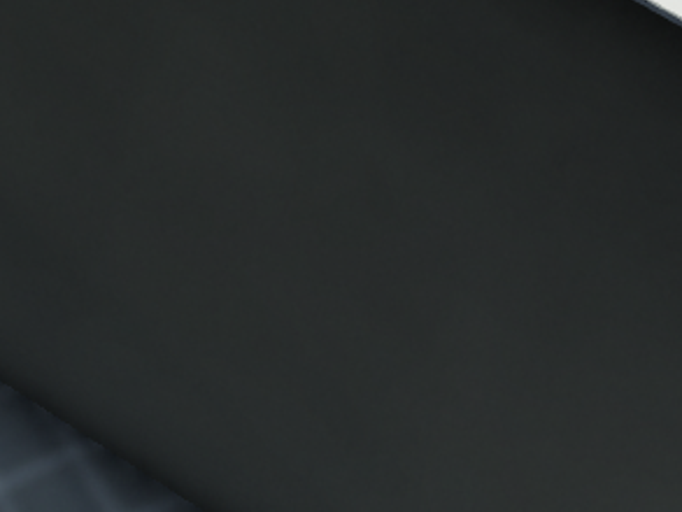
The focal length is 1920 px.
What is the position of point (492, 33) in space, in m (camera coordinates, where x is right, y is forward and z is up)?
(0.010, 0.133, 0.015)

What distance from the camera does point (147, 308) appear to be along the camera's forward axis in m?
0.18

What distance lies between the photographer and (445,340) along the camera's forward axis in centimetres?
16.0

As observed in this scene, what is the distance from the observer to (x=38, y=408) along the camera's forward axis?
0.669ft

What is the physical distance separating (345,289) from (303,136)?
1.7cm

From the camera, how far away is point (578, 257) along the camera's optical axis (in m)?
0.14

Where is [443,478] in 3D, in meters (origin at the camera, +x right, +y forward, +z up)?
(0.009, 0.175, -0.020)

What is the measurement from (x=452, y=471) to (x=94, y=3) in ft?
0.18

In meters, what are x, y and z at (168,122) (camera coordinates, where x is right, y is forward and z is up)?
(-0.014, 0.158, 0.011)

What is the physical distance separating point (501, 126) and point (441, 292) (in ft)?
0.07

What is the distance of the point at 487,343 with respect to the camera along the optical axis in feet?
0.52

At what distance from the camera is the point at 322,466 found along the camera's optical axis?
0.603 ft

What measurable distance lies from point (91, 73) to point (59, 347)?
0.142ft

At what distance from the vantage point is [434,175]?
14.6 cm

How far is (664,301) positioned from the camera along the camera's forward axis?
0.471 ft

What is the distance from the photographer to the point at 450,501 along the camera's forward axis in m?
0.18
